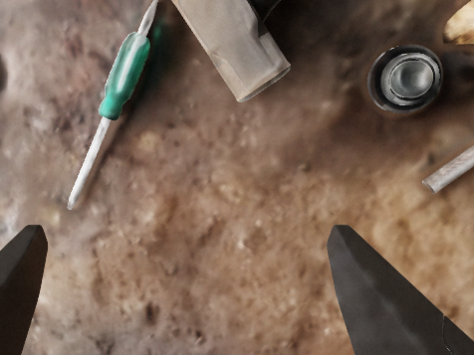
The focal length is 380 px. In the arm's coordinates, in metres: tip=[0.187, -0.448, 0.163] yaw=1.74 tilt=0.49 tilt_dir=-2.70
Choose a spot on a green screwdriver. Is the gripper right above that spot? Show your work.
Green screwdriver: pixel (118, 95)
Spot straight below the gripper: (217, 145)
Gap right in the image ≈ -0.067 m
Gap up in the image ≈ 0.036 m
Image right, in the arm's axes = (cos(yaw), sin(yaw)) = (cos(1.74), sin(1.74)) = (-0.168, 0.986)
Image up, in the arm's axes = (-sin(yaw), cos(yaw)) = (-0.986, -0.168)
Move = gap right × image right + gap up × image up = -0.067 × (-0.168, 0.986) + 0.036 × (-0.986, -0.168) = (-0.024, -0.072) m
New position = tip + move = (0.187, -0.448) + (-0.024, -0.072) = (0.163, -0.520) m
Distance to move = √((-0.024)² + (-0.072)²) = 0.076 m
Lined up (within 0.02 m)? 0.076 ≥ 0.02, so no
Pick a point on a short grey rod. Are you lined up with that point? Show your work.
Short grey rod: pixel (472, 158)
Spot straight below the gripper: (217, 145)
Gap right in the image ≈ 0.162 m
Gap up in the image ≈ -0.002 m
Image right, in the arm's axes = (cos(yaw), sin(yaw)) = (cos(1.74), sin(1.74)) = (-0.168, 0.986)
Image up, in the arm's axes = (-sin(yaw), cos(yaw)) = (-0.986, -0.168)
Move = gap right × image right + gap up × image up = 0.162 × (-0.168, 0.986) + (-0.002) × (-0.986, -0.168) = (-0.025, 0.160) m
New position = tip + move = (0.187, -0.448) + (-0.025, 0.160) = (0.162, -0.288) m
Distance to move = √((-0.025)² + 0.160²) = 0.162 m
Lined up (within 0.02 m)? 0.162 ≥ 0.02, so no
